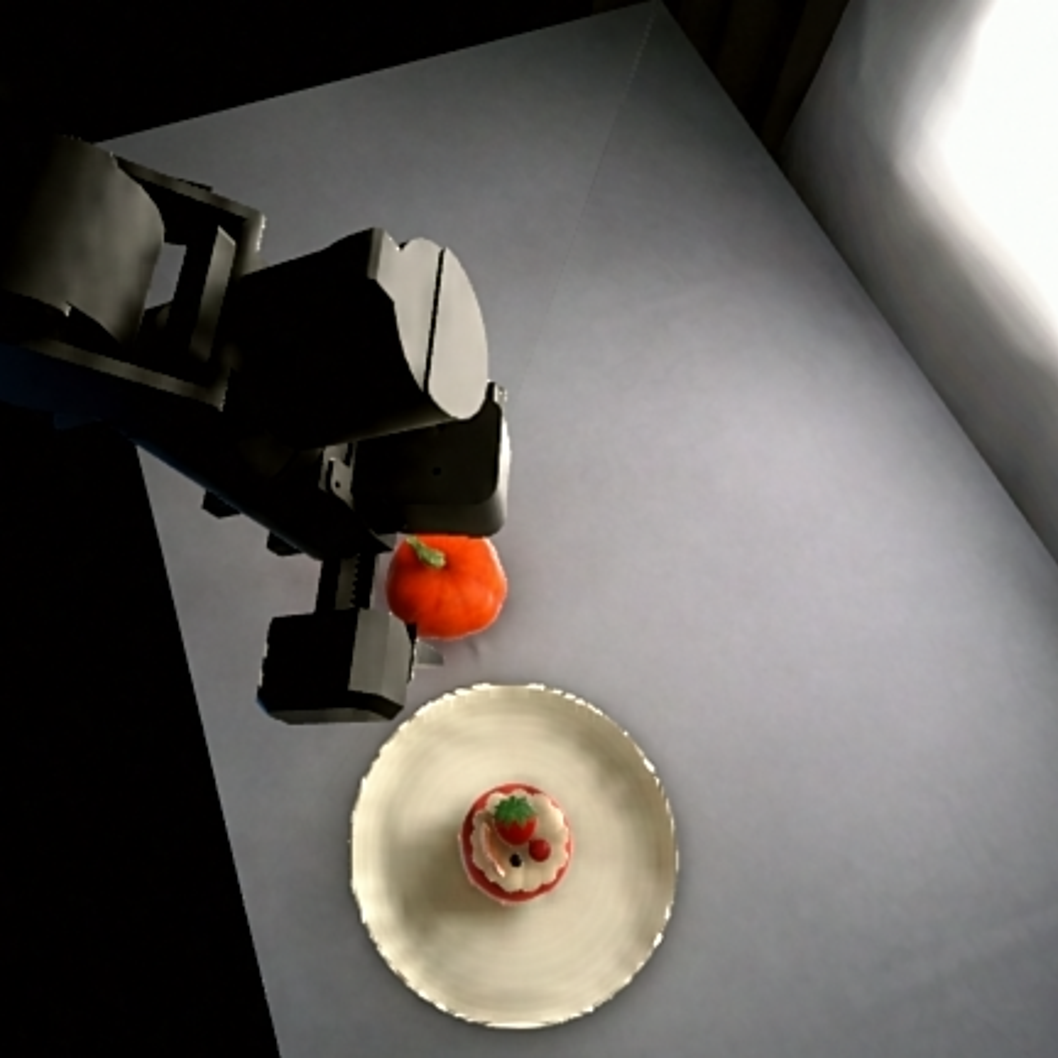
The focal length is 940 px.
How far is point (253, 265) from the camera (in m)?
0.30
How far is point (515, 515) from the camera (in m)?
0.69
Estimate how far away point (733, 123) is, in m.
0.86
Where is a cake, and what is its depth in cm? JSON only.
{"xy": [525, 851], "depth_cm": 53.6}
